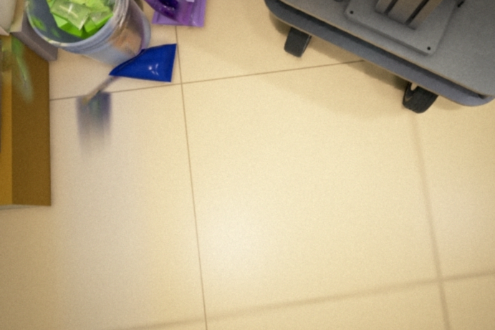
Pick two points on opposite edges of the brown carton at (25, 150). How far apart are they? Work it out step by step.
Actual span ≈ 35.2 cm
Edge pixels: (25, 45), (25, 208)
Apparent span = 208 - 45 = 163 px
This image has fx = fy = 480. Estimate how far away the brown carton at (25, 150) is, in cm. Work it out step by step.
Distance from the camera = focal length · actual span / apparent span = 480 · 35.2 / 163 = 103.7 cm
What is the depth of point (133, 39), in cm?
109.6
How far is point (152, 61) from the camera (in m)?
1.114
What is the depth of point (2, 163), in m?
0.939
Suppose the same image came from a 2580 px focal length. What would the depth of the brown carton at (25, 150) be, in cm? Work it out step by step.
Distance from the camera = focal length · actual span / apparent span = 2580 · 35.2 / 163 = 557.2 cm
